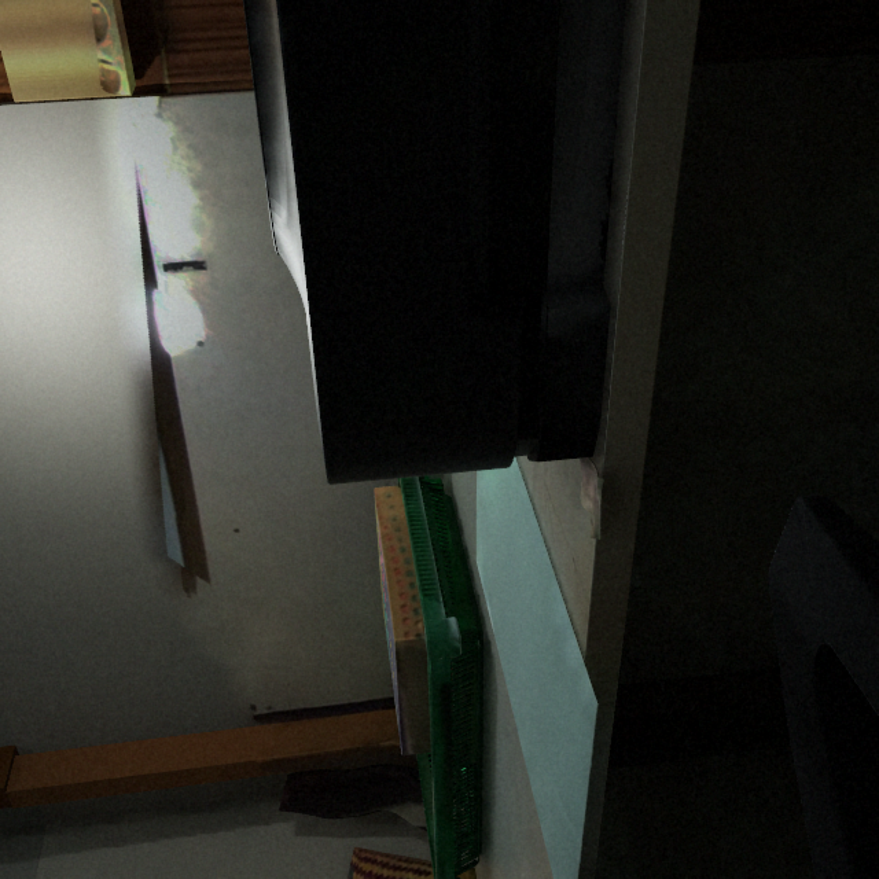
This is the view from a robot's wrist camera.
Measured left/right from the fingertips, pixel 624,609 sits 91 millimetres right.
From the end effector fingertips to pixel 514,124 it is 259 millimetres.
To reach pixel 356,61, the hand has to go left.
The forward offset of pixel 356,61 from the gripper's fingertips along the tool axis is 227 millimetres.
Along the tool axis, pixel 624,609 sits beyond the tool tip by 195 millimetres.
